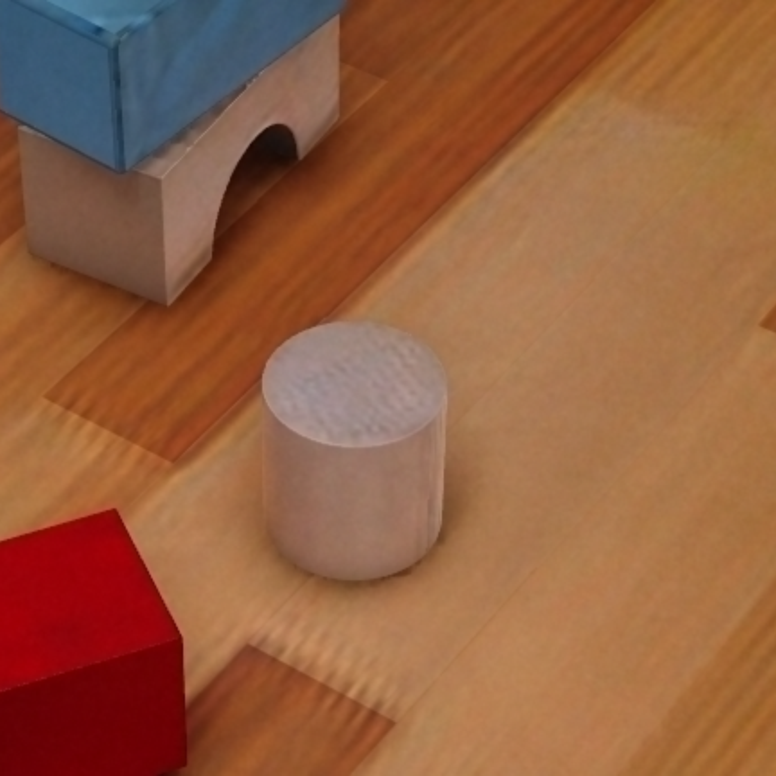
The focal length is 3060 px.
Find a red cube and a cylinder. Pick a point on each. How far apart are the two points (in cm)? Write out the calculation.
Red cube: pixel (31, 624), depth ≈ 44.1 cm
Cylinder: pixel (361, 421), depth ≈ 46.7 cm
Offset across the image ≈ 5.7 cm
Depth offset = 46.7 - 44.1 = 2.6 cm
Straight-line distance = sqrt(offset across the image^2 + depth offset^2) = sqrt(5.7^2 + 2.6^2) = 6.3 cm
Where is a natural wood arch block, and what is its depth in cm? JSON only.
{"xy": [157, 221], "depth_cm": 51.9}
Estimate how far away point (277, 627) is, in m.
0.478
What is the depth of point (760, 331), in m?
0.522
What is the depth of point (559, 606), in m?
0.478
